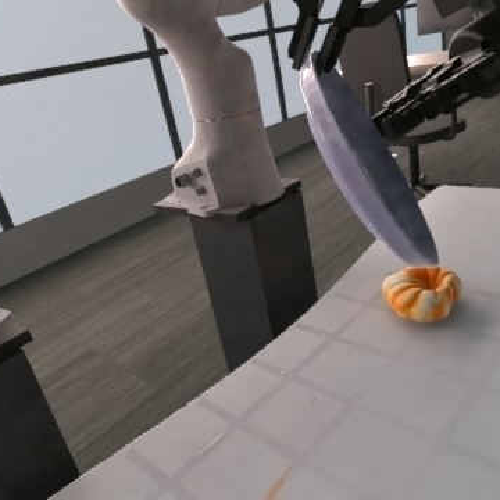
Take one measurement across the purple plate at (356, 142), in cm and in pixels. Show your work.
True span ≈ 16.6 cm
Edge pixels: (302, 65), (424, 267)
Span in the image = sqrt((424 - 302)^2 + (267 - 65)^2) = 236 px
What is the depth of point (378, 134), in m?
0.474
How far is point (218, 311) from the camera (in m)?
0.897
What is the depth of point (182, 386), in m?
1.702
